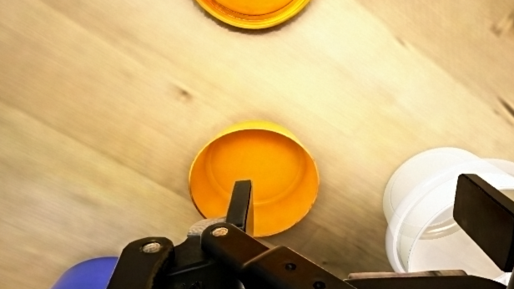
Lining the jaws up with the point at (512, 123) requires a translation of 4.9 inches to the right and 0.3 inches up.
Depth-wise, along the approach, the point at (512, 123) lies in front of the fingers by 3.1 inches.
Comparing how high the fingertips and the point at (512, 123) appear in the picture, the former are lower.
